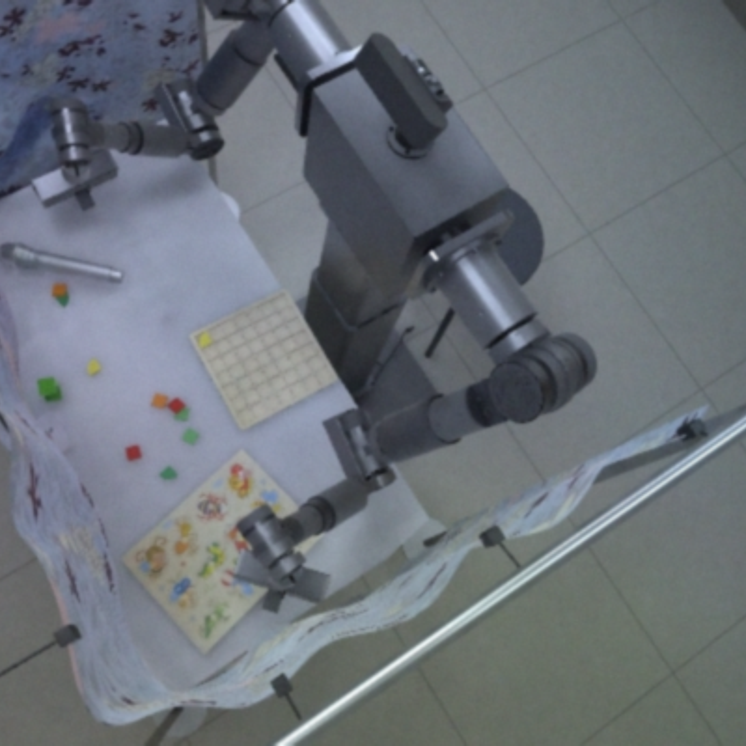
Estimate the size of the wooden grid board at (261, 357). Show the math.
Physical size ≈ 22.1 cm
Edge pixels: (214, 383), (311, 332)
Apparent size = √((311 - 214)² + (383 - 332)²) = 110 px
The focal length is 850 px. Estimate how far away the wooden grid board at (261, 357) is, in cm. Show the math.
Distance from the camera = focal length · physical size / apparent size = 850 · 22.1 / 110 = 170.8 cm
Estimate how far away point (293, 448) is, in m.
1.67
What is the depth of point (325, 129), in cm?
127.9
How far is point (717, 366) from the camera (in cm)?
266.5
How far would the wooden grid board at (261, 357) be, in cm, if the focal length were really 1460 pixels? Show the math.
Distance from the camera = focal length · physical size / apparent size = 1460 · 22.1 / 110 = 293.3 cm
